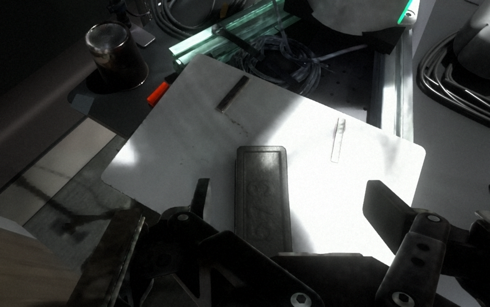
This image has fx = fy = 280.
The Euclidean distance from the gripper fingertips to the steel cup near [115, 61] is 31.0 cm.
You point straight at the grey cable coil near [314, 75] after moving 8.0 cm to the right and 4.4 cm up.
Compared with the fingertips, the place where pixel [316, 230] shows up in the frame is lower.
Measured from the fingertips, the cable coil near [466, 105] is 39.1 cm away.
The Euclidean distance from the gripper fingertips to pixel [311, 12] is 33.6 cm.
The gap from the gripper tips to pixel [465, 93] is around 40.2 cm.
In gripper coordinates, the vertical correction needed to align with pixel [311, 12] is 12.8 cm up.
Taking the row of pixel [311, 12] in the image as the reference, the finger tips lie below it.
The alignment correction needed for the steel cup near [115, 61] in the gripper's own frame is 18.8 cm to the left and 6.3 cm up.
